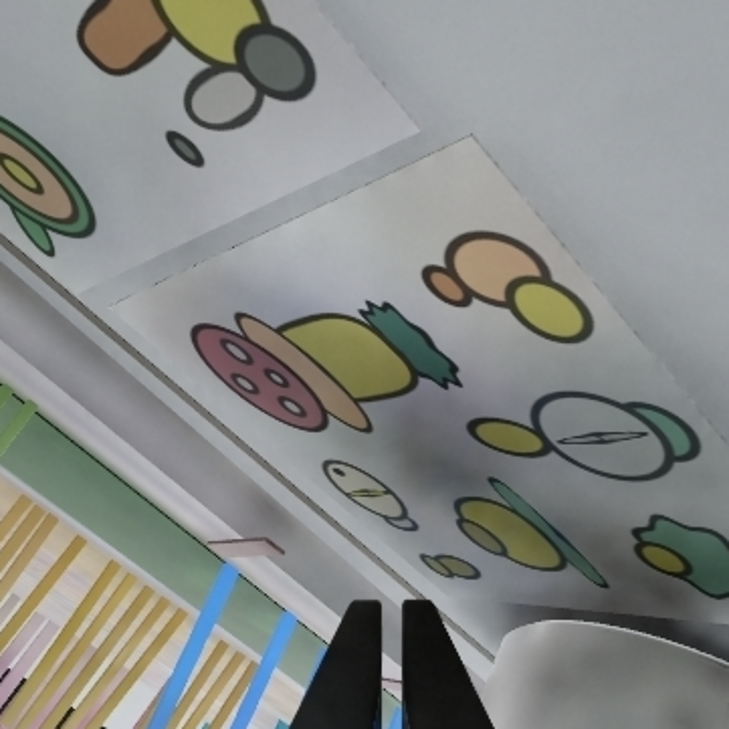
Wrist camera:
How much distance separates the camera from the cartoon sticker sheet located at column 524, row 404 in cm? 9.1
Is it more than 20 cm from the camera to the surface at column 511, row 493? no
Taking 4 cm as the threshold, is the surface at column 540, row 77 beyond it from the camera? yes
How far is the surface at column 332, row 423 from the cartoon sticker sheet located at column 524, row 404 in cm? 3.2
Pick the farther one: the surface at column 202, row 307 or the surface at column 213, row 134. surface at column 202, row 307
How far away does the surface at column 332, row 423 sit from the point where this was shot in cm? 11.5
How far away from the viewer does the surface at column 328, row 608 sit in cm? 15.9
